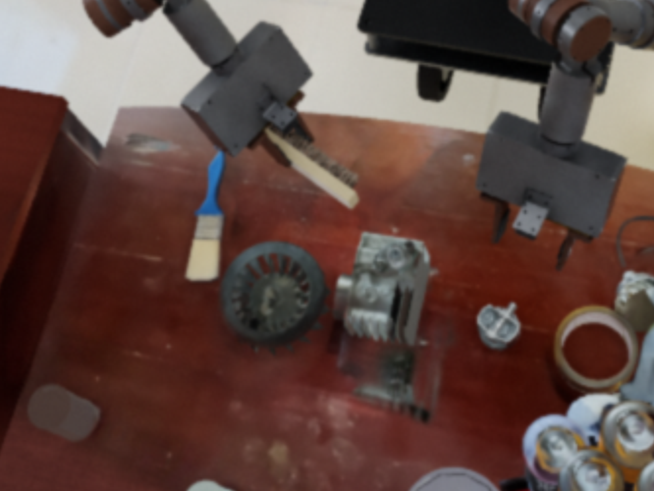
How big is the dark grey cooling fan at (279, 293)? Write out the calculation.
True size ≈ 13.5 cm
Edges: (236, 337), (314, 259)
Size in the image = √((314 - 236)² + (337 - 259)²) = 110 px
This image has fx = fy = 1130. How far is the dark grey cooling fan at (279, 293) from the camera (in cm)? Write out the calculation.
Depth = focal length · true size / size in the image = 1130 · 13.5 / 110 = 138.7 cm
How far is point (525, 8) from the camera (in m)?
1.126
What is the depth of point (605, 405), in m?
1.264
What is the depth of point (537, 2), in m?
1.116
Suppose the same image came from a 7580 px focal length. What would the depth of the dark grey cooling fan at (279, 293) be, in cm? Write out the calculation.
Depth = focal length · true size / size in the image = 7580 · 13.5 / 110 = 930.3 cm
